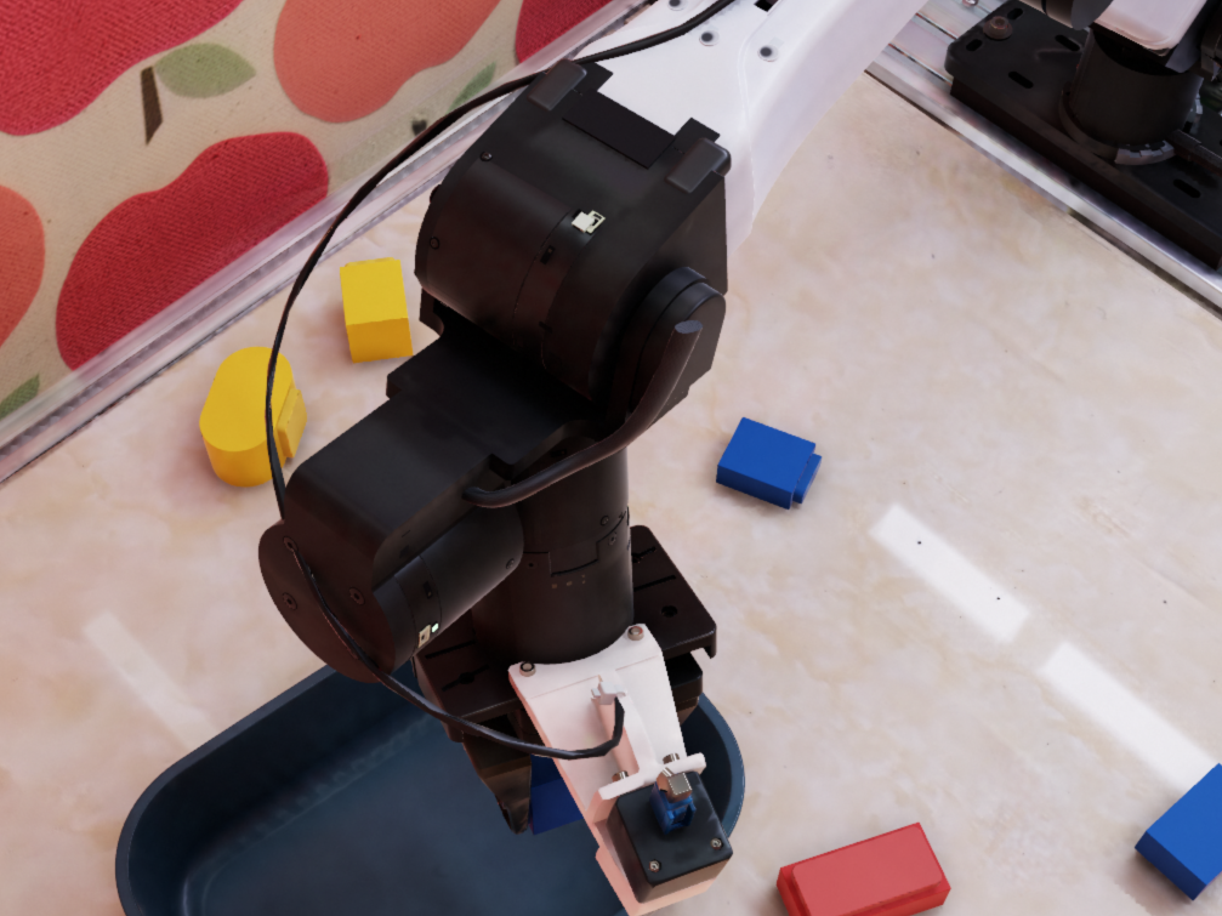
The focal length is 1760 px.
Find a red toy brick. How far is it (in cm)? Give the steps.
Location: (898, 866)
Edges: (787, 911), (937, 861)
Span in pixels = sqrt((937 - 787)^2 + (911 - 861)^2) = 158 px
True span ≈ 6.6 cm
Depth = focal length * true span / span in pixels = 1760 * 6.6 / 158 = 73.5 cm
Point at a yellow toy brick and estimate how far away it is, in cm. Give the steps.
Location: (361, 285)
Edges: (368, 259), (382, 358)
Span in pixels = sqrt((382 - 368)^2 + (358 - 259)^2) = 100 px
True span ≈ 5.2 cm
Depth = focal length * true span / span in pixels = 1760 * 5.2 / 100 = 91.5 cm
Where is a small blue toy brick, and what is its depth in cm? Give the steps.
Location: (765, 458)
Edges: (725, 447), (812, 480)
Span in pixels = sqrt((812 - 725)^2 + (480 - 447)^2) = 93 px
True span ≈ 4.5 cm
Depth = focal length * true span / span in pixels = 1760 * 4.5 / 93 = 85.2 cm
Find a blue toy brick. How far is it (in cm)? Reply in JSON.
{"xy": [1216, 815], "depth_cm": 74.2}
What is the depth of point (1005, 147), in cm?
97.2
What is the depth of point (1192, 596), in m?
0.823
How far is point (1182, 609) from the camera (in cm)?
82.0
